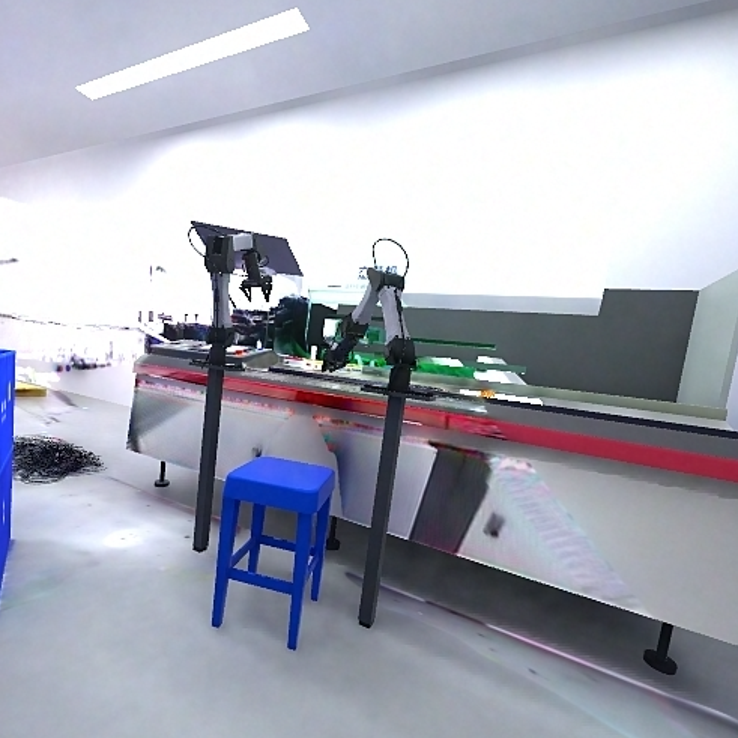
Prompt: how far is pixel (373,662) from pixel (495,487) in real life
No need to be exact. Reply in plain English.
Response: Measured in 3D, the distance from pixel (495,487) to pixel (373,662) is 0.6 m.

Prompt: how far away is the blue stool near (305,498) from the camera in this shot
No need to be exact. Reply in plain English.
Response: The depth at the blue stool near (305,498) is 1.0 m.

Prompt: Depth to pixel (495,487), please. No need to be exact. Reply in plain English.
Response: The depth of pixel (495,487) is 1.3 m.

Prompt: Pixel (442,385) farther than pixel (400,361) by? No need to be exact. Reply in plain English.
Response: How much farther pixel (442,385) is than pixel (400,361) from the camera: 0.5 m.

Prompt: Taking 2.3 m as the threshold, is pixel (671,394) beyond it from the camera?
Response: no

